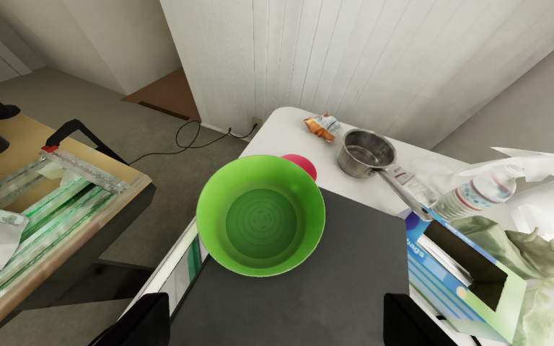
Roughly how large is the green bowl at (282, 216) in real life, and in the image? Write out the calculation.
Physical size ≈ 12.0 cm
Opposite edges: (196, 215), (325, 215)
Size in pixels = 325 - 196 = 129 px
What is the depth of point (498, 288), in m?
0.32
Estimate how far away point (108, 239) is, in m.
0.47
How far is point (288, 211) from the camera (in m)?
0.20
